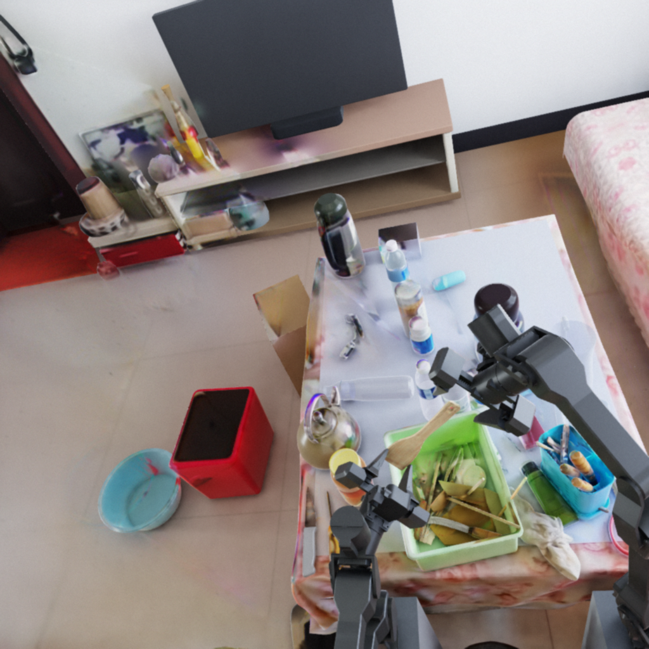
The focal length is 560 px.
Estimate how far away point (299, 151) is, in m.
2.647
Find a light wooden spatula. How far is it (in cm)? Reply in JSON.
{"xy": [406, 450], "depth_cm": 107.2}
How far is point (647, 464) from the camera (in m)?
0.696
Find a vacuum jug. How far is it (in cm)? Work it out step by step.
Location: (339, 250)
Opposite edges: (324, 194), (352, 277)
Size in the image = sqrt((352 - 324)^2 + (277 - 194)^2) = 88 px
True size ≈ 30.2 cm
Depth = focal length * true size / size in the image = 560 * 30.2 / 88 = 192.2 cm
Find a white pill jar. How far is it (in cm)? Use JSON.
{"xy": [424, 333], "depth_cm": 153.4}
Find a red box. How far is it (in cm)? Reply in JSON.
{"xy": [232, 437], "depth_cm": 182.0}
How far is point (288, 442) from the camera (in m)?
2.087
